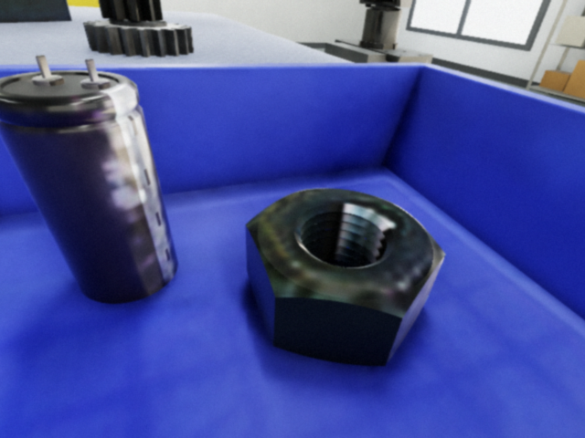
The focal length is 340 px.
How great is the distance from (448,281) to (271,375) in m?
0.062

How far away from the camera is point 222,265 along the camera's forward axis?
103 millimetres

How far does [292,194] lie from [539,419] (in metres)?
0.077

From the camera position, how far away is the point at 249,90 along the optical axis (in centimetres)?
12.8

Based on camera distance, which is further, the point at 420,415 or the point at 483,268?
the point at 483,268

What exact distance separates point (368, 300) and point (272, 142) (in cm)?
9.3

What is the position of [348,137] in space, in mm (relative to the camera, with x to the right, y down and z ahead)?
(26, -38, 156)

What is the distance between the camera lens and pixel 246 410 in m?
0.068

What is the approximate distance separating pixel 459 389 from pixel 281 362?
40 millimetres

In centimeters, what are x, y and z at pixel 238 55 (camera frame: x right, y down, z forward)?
(-3.1, -9.3, 19.1)

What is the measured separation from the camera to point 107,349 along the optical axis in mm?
78

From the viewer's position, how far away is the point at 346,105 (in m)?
0.147

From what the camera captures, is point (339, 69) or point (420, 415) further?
point (339, 69)

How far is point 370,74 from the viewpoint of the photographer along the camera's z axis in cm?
14.4

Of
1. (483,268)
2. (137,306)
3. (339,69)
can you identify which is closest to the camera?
(137,306)

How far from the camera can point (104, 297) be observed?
0.086 m

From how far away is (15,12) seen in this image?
0.809 feet
